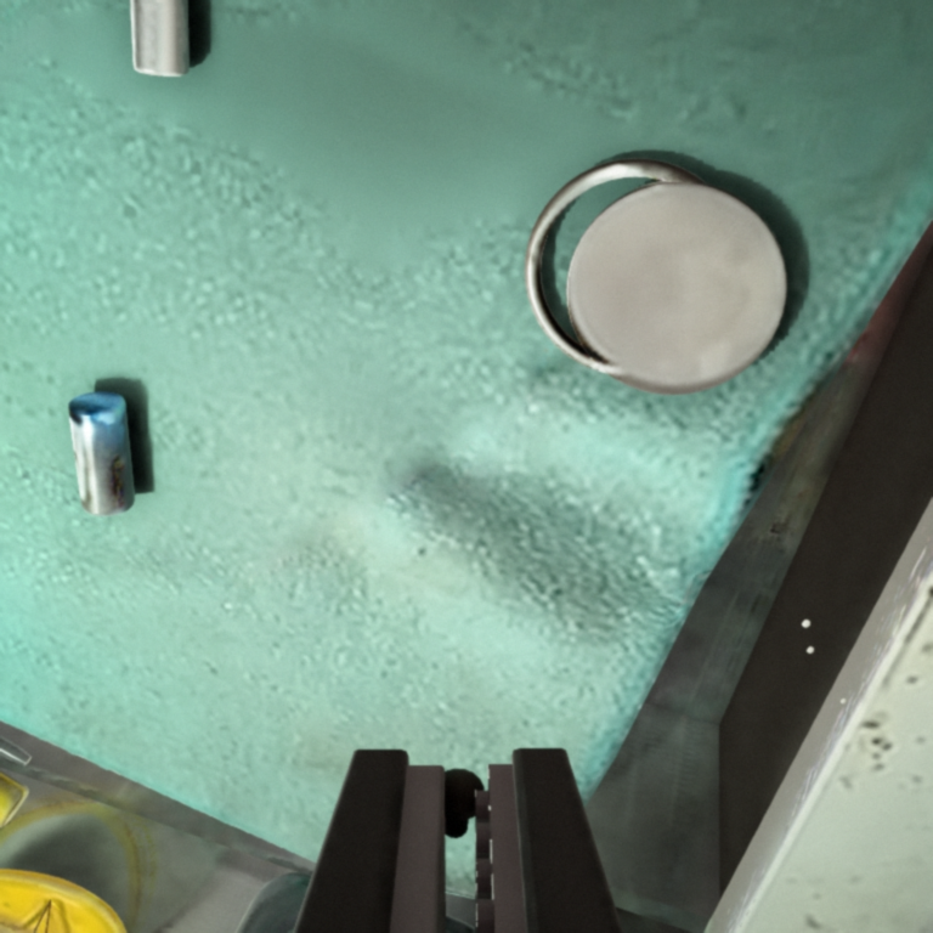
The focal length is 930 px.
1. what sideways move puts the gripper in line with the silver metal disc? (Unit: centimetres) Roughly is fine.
Right by 4 cm
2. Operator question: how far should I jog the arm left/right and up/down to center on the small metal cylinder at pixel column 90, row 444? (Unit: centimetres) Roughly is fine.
Left by 8 cm; up by 0 cm
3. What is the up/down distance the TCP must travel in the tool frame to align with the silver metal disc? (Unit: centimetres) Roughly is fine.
Up by 5 cm
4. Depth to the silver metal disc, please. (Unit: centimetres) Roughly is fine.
~16 cm
